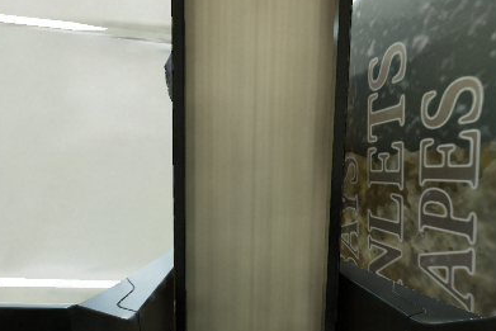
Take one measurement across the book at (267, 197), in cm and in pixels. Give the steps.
True size ~ 4.4 cm
Endpoints: (172, 197), (342, 197)
Size in the image = 342 - 172 = 170 px
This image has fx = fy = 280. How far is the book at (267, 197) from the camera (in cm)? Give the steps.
Distance = focal length * true size / size in the image = 280 * 4.4 / 170 = 7.2 cm
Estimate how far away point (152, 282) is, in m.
0.072
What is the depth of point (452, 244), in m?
0.092
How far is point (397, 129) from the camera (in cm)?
11.2
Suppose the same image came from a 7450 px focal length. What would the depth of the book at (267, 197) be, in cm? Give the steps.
Distance = focal length * true size / size in the image = 7450 * 4.4 / 170 = 192.8 cm
